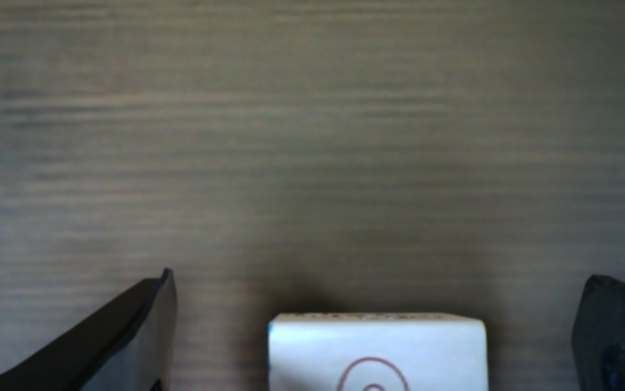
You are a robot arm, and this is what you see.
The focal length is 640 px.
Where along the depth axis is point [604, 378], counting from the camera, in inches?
Point [604, 378] sits about 4 inches away.
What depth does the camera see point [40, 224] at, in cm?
12 centimetres or so.
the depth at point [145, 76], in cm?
Its depth is about 12 centimetres.
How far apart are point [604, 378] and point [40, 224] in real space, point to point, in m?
Best guess: 0.10 metres.
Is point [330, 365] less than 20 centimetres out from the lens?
Yes
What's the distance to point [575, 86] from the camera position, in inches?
It's about 5 inches away.
